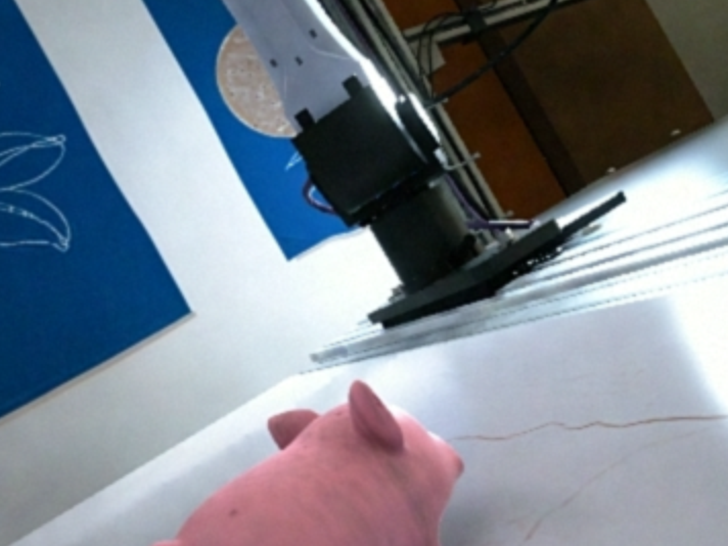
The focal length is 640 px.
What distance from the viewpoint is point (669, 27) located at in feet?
3.961

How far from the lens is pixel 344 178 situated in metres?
0.428

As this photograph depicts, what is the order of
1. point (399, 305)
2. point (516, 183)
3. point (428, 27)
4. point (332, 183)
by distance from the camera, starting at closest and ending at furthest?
point (332, 183) < point (399, 305) < point (428, 27) < point (516, 183)

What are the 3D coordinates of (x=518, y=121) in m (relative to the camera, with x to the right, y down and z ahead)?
(0.255, -0.250, 1.050)

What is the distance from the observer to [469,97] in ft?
3.372

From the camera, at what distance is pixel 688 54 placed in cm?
120.9

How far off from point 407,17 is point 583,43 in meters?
0.336

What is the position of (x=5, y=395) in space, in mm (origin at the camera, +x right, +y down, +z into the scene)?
(-370, 126, 654)

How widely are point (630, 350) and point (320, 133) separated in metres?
0.306

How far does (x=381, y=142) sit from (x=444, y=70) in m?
0.664

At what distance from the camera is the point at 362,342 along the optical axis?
550 mm

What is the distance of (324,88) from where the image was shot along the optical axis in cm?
41.3

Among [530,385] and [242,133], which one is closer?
[530,385]

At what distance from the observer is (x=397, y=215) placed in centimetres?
43.9

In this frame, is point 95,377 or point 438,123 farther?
point 438,123

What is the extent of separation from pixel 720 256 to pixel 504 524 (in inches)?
5.51

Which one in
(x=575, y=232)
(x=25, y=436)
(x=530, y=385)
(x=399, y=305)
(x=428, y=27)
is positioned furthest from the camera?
(x=428, y=27)

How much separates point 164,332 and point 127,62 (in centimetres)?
32.7

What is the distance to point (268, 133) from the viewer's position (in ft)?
2.614

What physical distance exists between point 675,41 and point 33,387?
3.989 ft

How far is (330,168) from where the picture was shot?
0.426 meters

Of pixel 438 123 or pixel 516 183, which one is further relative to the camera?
pixel 516 183

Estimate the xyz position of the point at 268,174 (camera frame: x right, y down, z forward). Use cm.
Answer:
(-11.7, -12.2, 78.6)
